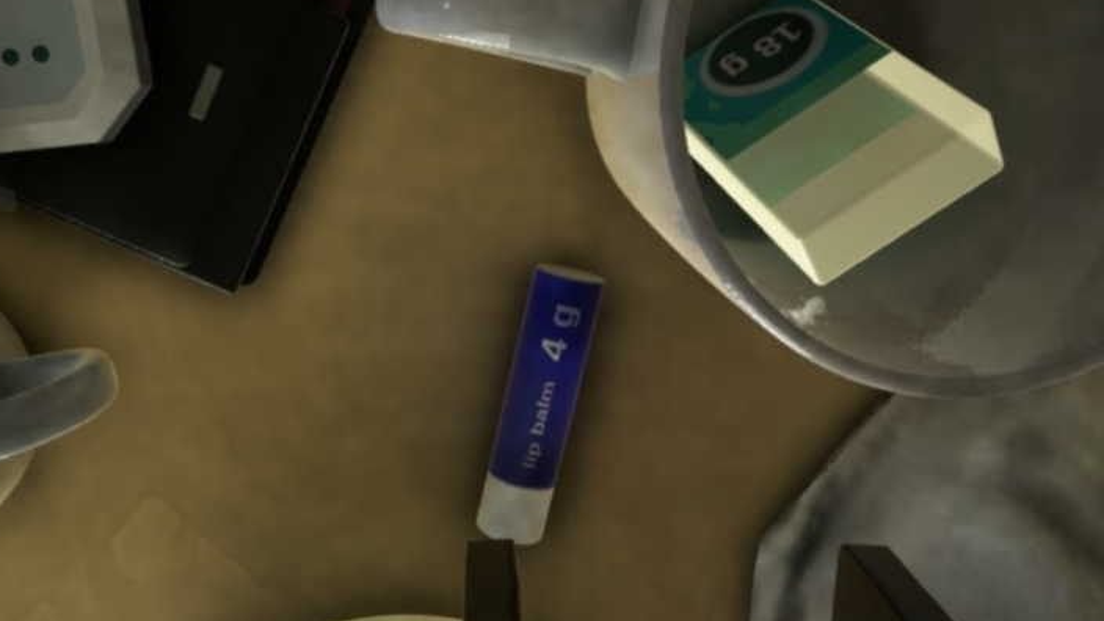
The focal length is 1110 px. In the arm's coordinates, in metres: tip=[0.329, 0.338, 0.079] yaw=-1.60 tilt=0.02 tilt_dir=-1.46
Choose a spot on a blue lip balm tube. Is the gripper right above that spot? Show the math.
Blue lip balm tube: at (573, 311)
Spot straight below the gripper: (581, 388)
Error right in the image ≈ -0.005 m
Error up in the image ≈ 0.023 m
Image right, in the arm's axes = (cos(yaw), sin(yaw)) = (cos(-1.60), sin(-1.60)) = (-0.029, -1.000)
Image up, in the arm's axes = (-sin(yaw), cos(yaw)) = (1.000, -0.029)
Move = error right · image right + error up · image up = -0.005 · (-0.029, -1.000) + 0.023 · (1.000, -0.029) = (0.023, 0.004) m
Target = tip + move = (0.329, 0.338) + (0.023, 0.004) = (0.352, 0.342) m
Length of the move = √(0.023² + 0.004²) = 0.023 m
Lined up (within 0.02 m)? 0.023 ≥ 0.02, so no
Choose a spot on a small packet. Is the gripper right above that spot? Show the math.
Small packet: at (814, 107)
Spot straight below the gripper: (581, 388)
Error right in the image ≈ 0.038 m
Error up in the image ≈ 0.071 m
Image right, in the arm's axes = (cos(yaw), sin(yaw)) = (cos(-1.60), sin(-1.60)) = (-0.029, -1.000)
Image up, in the arm's axes = (-sin(yaw), cos(yaw)) = (1.000, -0.029)
Move = error right · image right + error up · image up = 0.038 · (-0.029, -1.000) + 0.071 · (1.000, -0.029) = (0.070, -0.040) m
Target = tip + move = (0.329, 0.338) + (0.070, -0.040) = (0.399, 0.298) m
Length of the move = √(0.070² + (-0.040)²) = 0.081 m
Lined up (within 0.02 m)? 0.081 ≥ 0.02, so no
